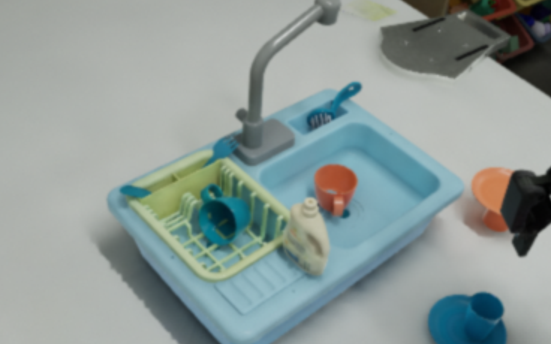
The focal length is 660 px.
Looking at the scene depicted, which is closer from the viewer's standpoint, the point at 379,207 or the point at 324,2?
the point at 324,2

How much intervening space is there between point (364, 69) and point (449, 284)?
48.7 centimetres

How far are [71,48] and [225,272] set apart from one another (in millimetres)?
644

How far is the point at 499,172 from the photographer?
0.947 metres

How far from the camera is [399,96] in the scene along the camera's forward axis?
1159 mm

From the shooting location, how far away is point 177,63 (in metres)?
1.180

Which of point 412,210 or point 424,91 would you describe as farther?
point 424,91

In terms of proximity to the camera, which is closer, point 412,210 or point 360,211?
point 412,210

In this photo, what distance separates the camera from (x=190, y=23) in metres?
1.277

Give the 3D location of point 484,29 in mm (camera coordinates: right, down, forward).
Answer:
(425, -291, 1328)

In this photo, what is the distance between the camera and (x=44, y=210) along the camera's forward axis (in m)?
0.916

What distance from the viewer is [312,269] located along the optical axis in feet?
2.389

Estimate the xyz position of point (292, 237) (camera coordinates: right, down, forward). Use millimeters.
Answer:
(19, 71, 720)

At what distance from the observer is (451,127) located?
3.628ft

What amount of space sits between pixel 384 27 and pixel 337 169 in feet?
1.573

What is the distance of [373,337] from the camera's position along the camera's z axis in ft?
2.632

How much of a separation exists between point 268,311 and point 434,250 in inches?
12.27
